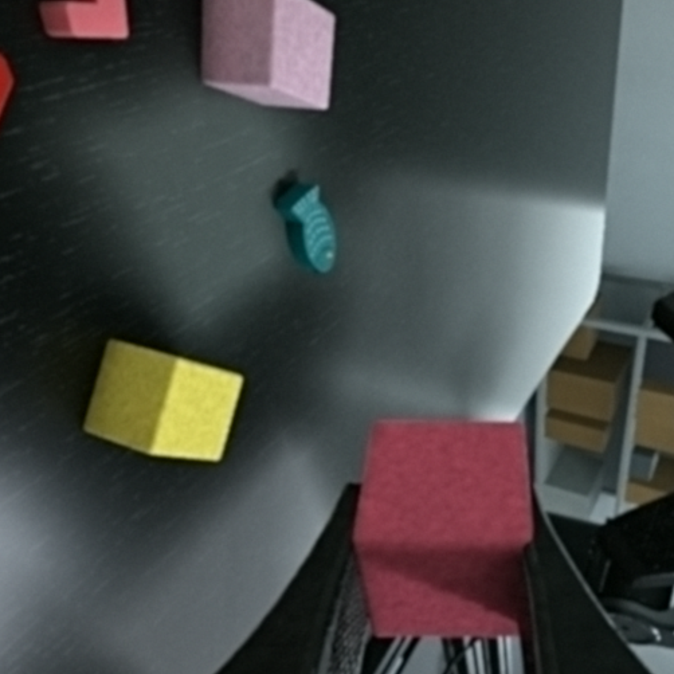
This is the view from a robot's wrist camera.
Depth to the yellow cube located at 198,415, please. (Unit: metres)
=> 0.245
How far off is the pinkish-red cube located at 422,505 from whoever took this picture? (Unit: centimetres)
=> 12.1
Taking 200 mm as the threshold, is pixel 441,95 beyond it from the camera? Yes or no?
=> yes
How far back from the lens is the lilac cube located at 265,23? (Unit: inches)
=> 9.8
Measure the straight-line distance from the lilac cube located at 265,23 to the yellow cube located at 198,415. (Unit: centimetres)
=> 13.9
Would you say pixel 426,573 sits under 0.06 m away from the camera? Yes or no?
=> no
